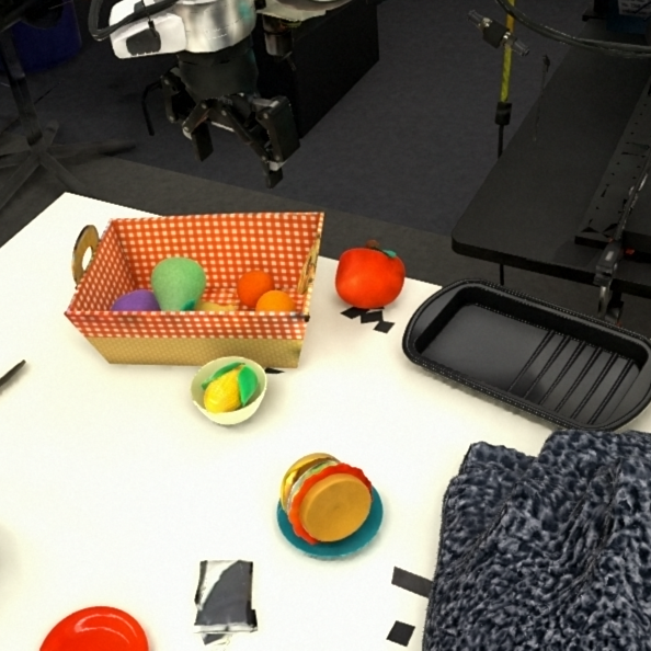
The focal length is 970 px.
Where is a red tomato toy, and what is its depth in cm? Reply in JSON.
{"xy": [360, 269], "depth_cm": 109.3}
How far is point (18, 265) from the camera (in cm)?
129.9
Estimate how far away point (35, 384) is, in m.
1.109
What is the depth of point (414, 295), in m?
1.143
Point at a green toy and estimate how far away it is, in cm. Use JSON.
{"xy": [181, 292], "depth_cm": 108.7}
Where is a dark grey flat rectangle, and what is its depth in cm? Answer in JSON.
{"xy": [224, 590], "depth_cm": 85.8}
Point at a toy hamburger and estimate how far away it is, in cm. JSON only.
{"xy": [328, 497], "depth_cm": 84.4}
